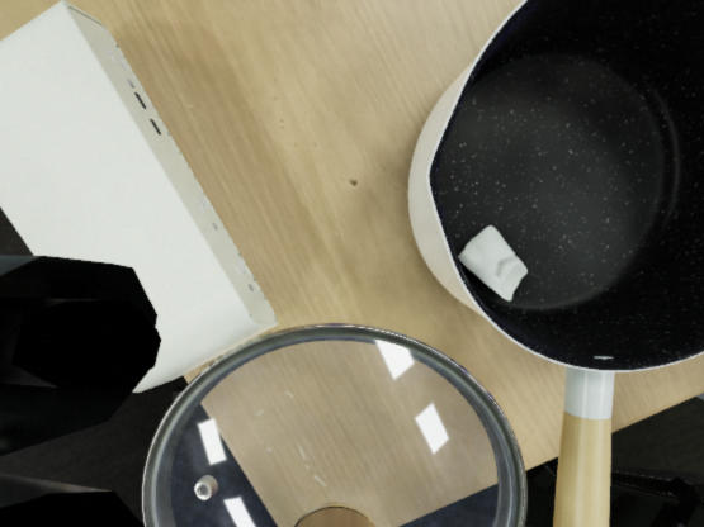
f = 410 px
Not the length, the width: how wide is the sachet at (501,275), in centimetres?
2.5 centimetres wide.
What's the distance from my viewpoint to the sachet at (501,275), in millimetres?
Around 236 millimetres.
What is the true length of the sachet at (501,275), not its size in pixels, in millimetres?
Roughly 38 millimetres at its longest.
